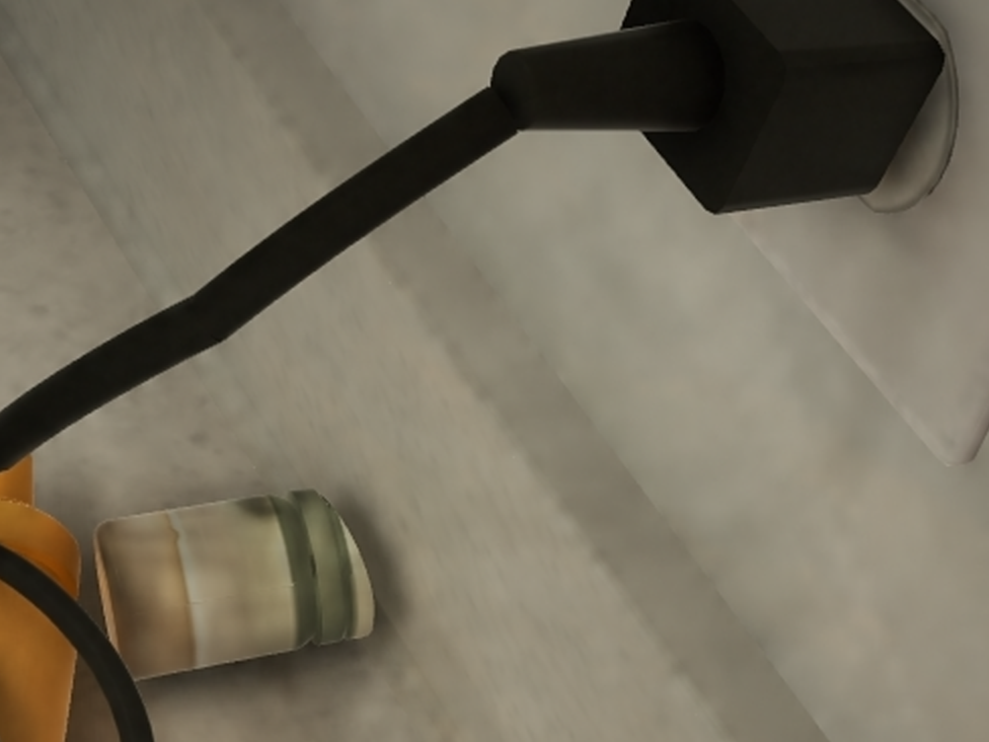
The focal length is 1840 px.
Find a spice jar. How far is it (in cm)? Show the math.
Location: (223, 576)
Edge pixels: (103, 603), (360, 554)
Apparent size = sqrt((360 - 103)^2 + (603 - 554)^2) = 262 px
Actual size: about 5.2 cm
Depth = focal length * actual size / apparent size = 1840 * 5.2 / 262 = 36.5 cm
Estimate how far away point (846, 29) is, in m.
0.20
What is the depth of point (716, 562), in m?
0.30
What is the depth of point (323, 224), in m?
0.19
